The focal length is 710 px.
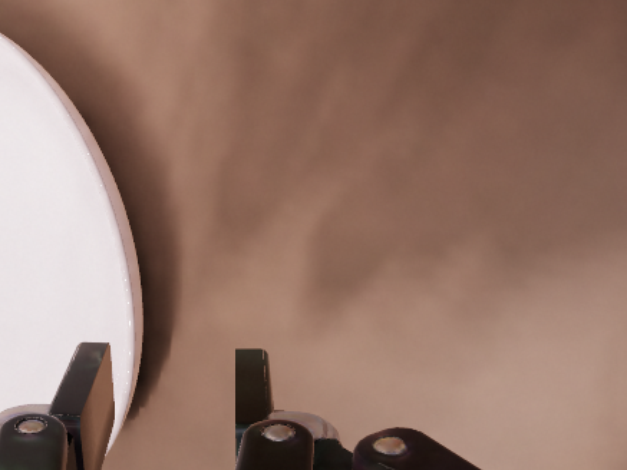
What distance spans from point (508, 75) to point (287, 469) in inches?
4.03

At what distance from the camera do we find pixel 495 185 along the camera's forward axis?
0.551 ft

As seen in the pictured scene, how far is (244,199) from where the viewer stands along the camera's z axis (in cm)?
19.6

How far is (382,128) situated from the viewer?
175mm

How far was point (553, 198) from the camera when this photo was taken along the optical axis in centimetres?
16.3

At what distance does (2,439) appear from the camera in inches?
4.27

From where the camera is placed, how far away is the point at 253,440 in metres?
0.116

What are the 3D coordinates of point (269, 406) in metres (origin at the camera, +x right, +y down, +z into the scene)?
(-0.008, 0.033, 0.135)

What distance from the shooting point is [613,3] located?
14.7cm

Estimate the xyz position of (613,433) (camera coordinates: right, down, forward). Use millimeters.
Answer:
(78, 53, 170)

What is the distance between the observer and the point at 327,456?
0.401 feet

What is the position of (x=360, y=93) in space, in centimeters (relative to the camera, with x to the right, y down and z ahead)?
(1.2, -3.5, 17.5)

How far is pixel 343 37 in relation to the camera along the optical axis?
0.569ft
